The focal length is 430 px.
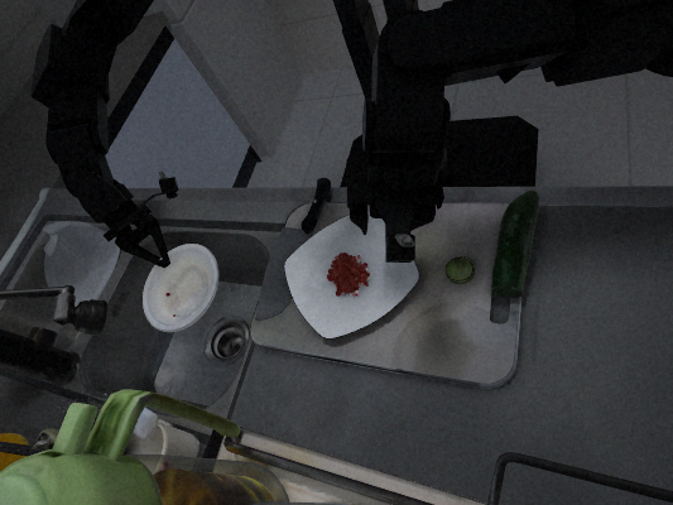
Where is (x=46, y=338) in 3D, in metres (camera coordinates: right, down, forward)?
(-0.515, 0.154, 0.730)

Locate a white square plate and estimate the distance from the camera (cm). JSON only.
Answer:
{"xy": [331, 240], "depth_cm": 69.4}

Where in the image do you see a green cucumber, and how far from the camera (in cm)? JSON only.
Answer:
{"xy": [524, 210], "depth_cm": 57.8}

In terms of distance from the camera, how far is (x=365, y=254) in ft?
2.18

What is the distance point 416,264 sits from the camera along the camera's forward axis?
612 millimetres

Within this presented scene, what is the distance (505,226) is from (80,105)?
67.5cm

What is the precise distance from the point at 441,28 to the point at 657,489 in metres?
0.35

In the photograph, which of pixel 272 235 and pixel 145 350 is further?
pixel 145 350

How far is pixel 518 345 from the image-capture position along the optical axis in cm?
54.0

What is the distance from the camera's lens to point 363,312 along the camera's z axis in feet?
2.02

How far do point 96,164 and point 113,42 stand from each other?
1.030 ft

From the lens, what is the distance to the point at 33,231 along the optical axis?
1041 mm

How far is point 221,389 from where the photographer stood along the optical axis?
0.86 metres

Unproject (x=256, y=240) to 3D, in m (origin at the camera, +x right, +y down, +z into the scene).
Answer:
(-0.149, -0.022, 0.793)

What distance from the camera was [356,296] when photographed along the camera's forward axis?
62.8 centimetres

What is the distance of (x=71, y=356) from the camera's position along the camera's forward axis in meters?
0.78

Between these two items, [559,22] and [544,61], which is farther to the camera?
[544,61]

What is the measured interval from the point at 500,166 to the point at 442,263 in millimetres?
827

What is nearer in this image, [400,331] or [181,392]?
[400,331]

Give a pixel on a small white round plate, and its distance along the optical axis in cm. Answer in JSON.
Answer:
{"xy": [201, 279], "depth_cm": 69.5}
